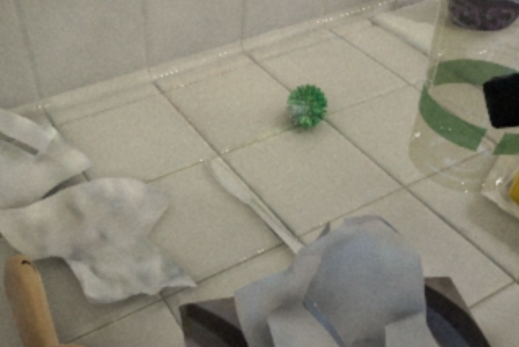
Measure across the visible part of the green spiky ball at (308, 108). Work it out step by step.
Real span: about 3.9 cm
Endpoints: (301, 86), (314, 126)
Span in pixels = sqrt((314 - 301)^2 + (126 - 86)^2) = 42 px
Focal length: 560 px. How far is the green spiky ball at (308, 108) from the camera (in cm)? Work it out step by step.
Distance = focal length * real span / span in pixels = 560 * 3.9 / 42 = 52.0 cm
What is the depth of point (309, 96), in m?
0.495
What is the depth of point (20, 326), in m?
0.321
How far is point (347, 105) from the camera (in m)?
0.538
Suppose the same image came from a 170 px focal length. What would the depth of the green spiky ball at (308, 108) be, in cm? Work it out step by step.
Distance = focal length * real span / span in pixels = 170 * 3.9 / 42 = 15.8 cm
